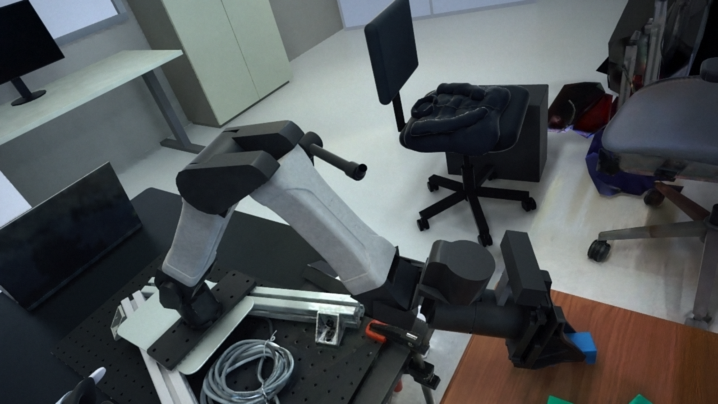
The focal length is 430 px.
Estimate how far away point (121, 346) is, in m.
0.809
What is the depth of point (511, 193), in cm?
189.3
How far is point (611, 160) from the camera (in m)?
1.281
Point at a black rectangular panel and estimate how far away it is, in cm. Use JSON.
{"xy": [76, 220], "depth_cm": 98.3}
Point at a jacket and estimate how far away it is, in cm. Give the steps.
Location: (435, 114)
Edges: (411, 115), (498, 121)
Size in the image = sqrt((498 - 411)^2 + (121 - 115)^2) = 87 px
Physical size: about 33.3 cm
Depth = focal length * physical size / size in the image = 430 * 33.3 / 87 = 164.6 cm
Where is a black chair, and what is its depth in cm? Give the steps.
Location: (389, 61)
Edges: (385, 7), (406, 148)
Size in the image = sqrt((406 - 385)^2 + (148 - 7)^2) = 143 px
Physical size: about 52.0 cm
Depth = focal length * physical size / size in the image = 430 * 52.0 / 143 = 156.4 cm
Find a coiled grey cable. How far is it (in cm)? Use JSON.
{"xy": [281, 369], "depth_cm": 66.7}
